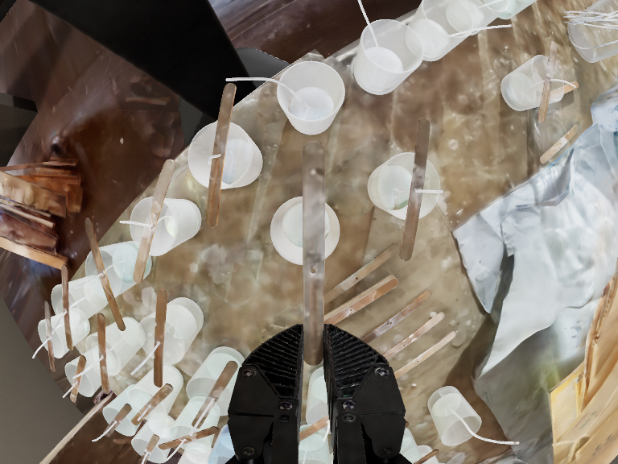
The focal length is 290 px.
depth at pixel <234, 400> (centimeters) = 9
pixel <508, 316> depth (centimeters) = 24
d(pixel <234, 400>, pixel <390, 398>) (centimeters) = 6
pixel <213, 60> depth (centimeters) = 44
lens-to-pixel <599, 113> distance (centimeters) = 25
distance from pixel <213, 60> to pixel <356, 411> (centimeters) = 56
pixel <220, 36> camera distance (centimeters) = 39
